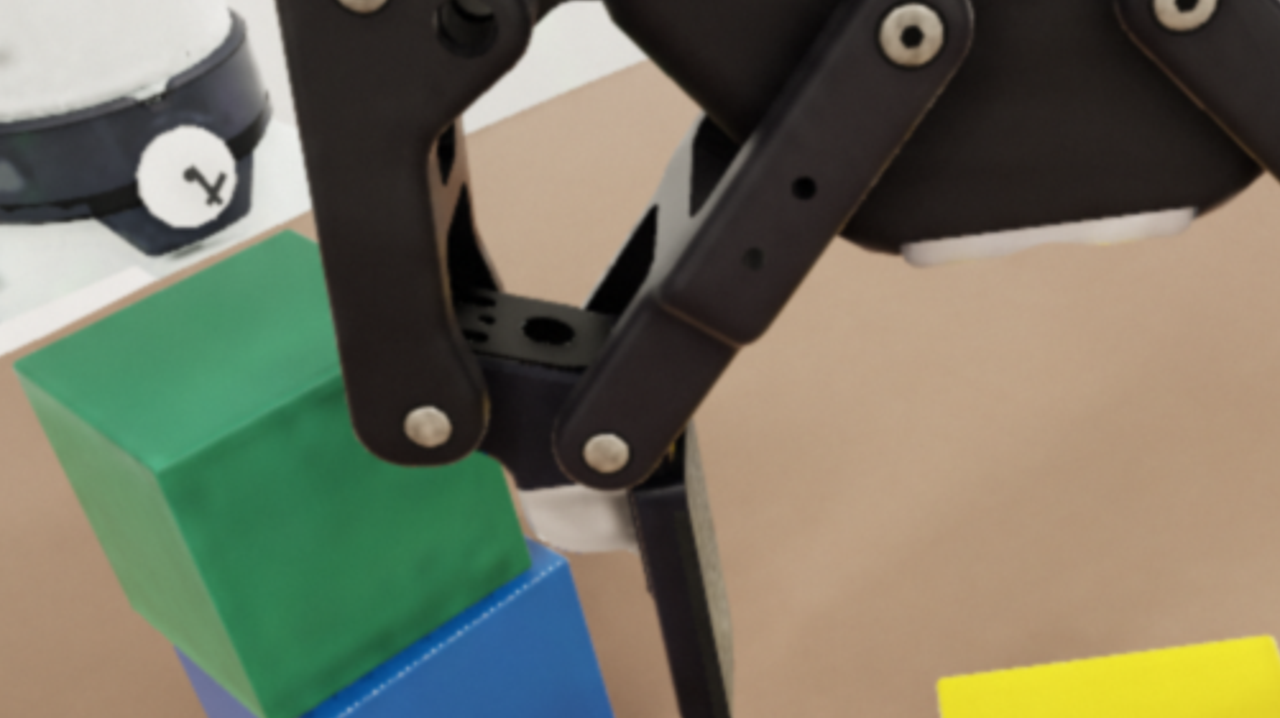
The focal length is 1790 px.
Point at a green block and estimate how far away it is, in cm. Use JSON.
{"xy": [236, 481], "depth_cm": 24.2}
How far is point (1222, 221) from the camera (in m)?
0.454
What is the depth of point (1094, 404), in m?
0.392
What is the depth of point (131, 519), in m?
0.258
